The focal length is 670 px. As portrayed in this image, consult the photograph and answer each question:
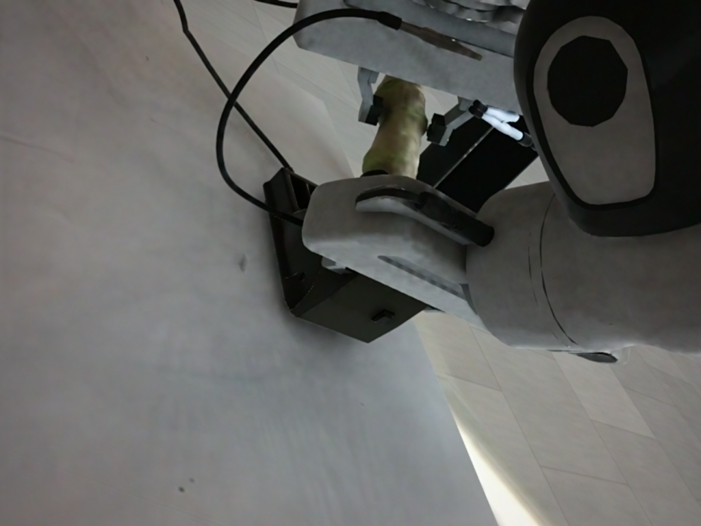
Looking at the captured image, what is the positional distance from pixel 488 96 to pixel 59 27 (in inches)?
14.02

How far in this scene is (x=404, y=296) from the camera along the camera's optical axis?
451mm

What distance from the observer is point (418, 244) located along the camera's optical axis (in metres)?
0.327

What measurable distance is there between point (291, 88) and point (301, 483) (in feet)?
1.844

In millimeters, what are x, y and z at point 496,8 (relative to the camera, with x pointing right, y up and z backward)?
(96, 167, -444)

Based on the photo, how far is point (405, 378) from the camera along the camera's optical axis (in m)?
0.538

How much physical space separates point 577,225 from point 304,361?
0.774ft

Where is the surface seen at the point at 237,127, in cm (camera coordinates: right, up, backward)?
(-10.9, 13.1, -65.1)

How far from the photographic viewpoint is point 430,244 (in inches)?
13.03

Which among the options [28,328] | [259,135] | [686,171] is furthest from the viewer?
[259,135]

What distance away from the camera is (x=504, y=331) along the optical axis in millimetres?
342

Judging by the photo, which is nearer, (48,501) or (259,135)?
(48,501)

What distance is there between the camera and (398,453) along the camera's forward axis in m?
0.464

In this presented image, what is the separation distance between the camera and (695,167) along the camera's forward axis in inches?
9.24

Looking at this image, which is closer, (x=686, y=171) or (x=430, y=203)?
(x=686, y=171)

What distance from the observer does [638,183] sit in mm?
245

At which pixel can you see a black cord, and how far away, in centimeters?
[183,17], 60.3 centimeters

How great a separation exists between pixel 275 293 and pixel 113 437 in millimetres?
195
